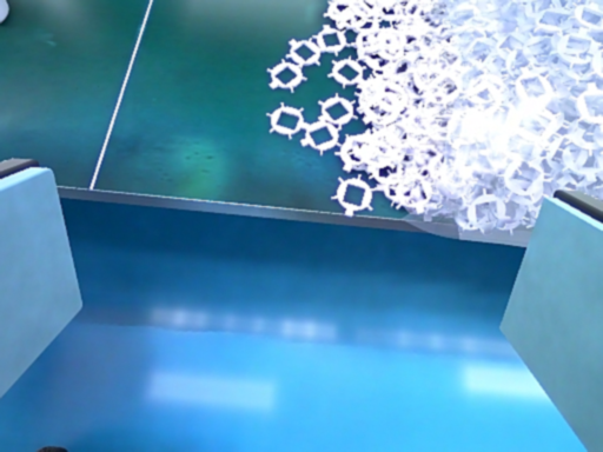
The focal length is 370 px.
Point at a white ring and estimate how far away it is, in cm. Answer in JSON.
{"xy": [291, 112], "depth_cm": 44.1}
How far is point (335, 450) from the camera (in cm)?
99.8
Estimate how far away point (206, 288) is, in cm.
113.5
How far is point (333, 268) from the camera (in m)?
1.172
